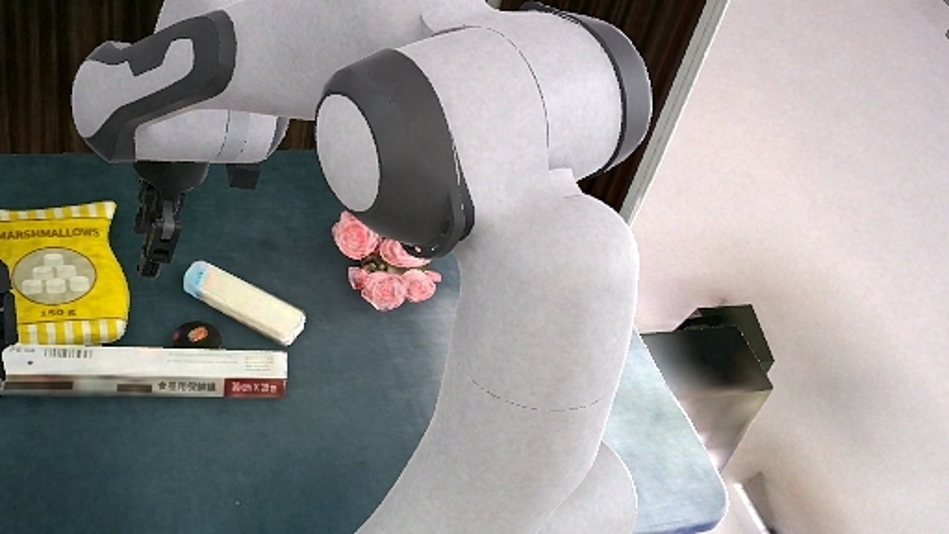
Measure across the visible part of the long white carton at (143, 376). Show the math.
True size ≈ 5.4 cm
Opposite edges: (143, 348), (143, 396)
Apparent size = 396 − 348 = 48 px
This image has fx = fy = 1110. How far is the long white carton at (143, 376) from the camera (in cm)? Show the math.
Depth = focal length × true size ÷ apparent size = 1110 × 5.4 ÷ 48 = 124.9 cm
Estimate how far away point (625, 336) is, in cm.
65.7
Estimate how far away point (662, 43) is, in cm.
153.3
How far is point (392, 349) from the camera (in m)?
1.407
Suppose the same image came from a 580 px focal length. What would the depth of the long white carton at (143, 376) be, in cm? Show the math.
Depth = focal length × true size ÷ apparent size = 580 × 5.4 ÷ 48 = 65.2 cm
